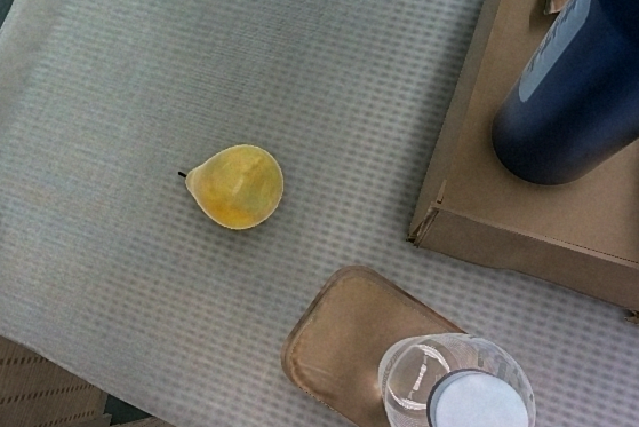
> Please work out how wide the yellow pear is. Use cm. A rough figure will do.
8 cm
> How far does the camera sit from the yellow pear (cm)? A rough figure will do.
39 cm
